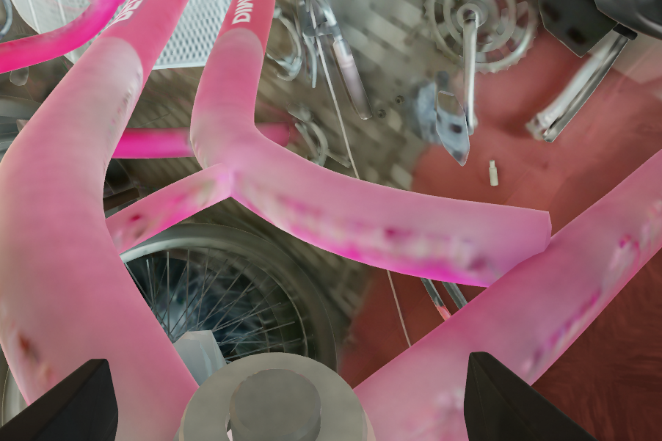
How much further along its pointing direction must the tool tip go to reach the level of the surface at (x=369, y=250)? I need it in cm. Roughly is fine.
10 cm.
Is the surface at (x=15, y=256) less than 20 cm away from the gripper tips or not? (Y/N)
Y.
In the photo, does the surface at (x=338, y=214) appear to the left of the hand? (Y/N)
N.
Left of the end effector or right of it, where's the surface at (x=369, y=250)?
Right.
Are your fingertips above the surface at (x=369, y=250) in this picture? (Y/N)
N.
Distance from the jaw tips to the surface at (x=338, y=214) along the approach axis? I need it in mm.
107 mm.
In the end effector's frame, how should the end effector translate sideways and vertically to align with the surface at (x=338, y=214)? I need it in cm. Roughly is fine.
2 cm right and 3 cm down.
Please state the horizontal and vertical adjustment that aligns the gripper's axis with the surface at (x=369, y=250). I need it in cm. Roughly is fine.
3 cm right and 4 cm down.
